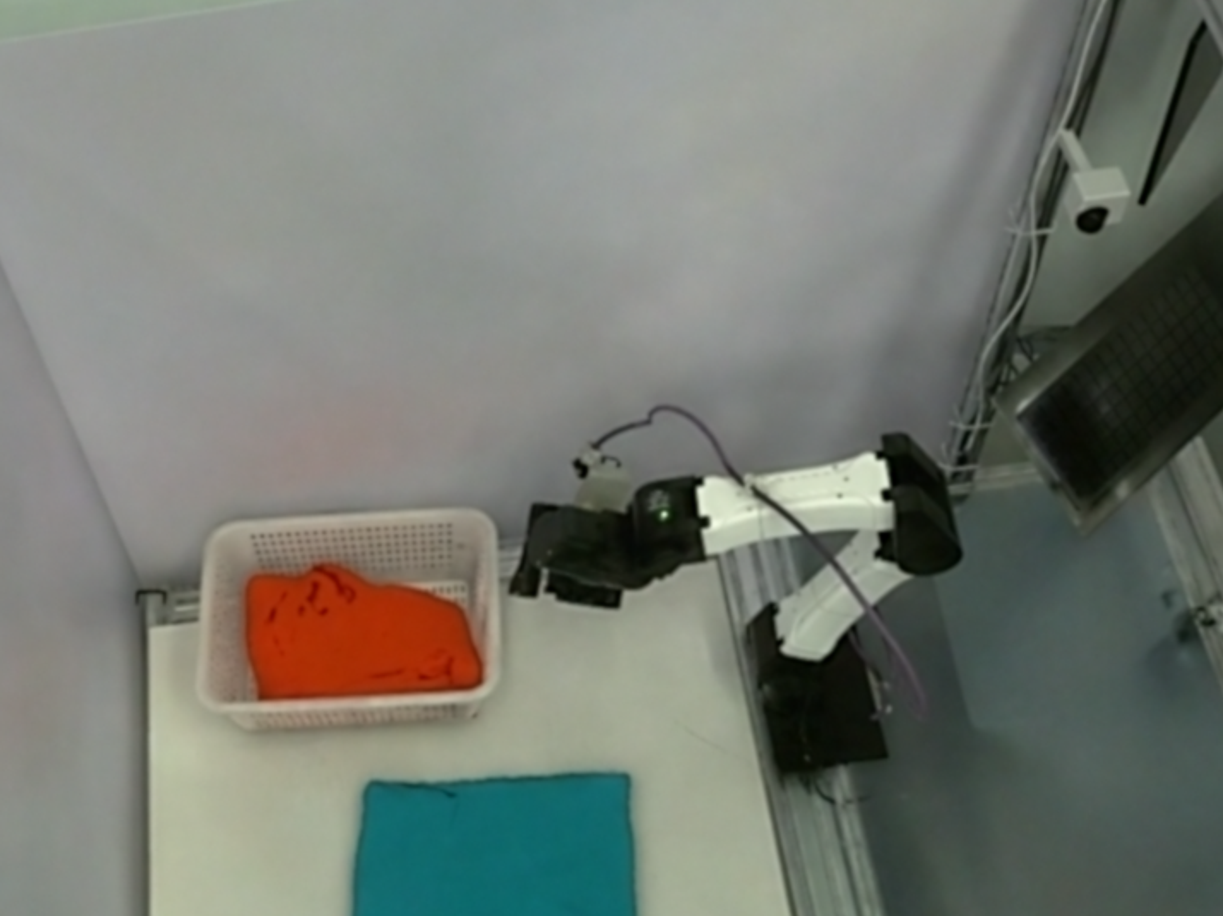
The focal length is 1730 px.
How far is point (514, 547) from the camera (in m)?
2.174
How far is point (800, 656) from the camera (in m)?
1.853
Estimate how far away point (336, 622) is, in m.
2.044
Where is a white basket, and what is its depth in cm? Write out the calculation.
Location: (483, 567)
Edge pixels: (198, 626), (499, 611)
Apparent size = √((499 - 198)² + (626 - 611)²) = 301 px
Real size ≈ 34.9 cm
Depth = focal length × real size / apparent size = 1730 × 34.9 / 301 = 200.6 cm
